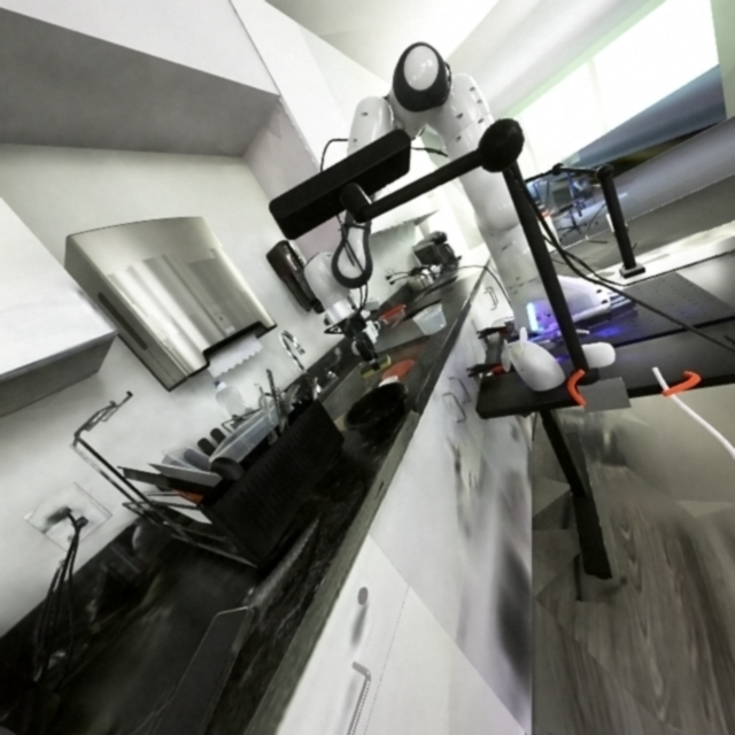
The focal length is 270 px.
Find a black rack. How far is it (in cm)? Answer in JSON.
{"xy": [268, 492], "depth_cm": 41.2}
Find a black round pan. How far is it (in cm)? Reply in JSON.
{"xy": [379, 402], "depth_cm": 73.1}
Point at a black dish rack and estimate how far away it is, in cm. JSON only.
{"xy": [198, 536], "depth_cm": 61.2}
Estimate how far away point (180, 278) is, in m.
0.711
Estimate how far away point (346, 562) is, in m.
0.397
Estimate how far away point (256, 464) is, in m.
0.410
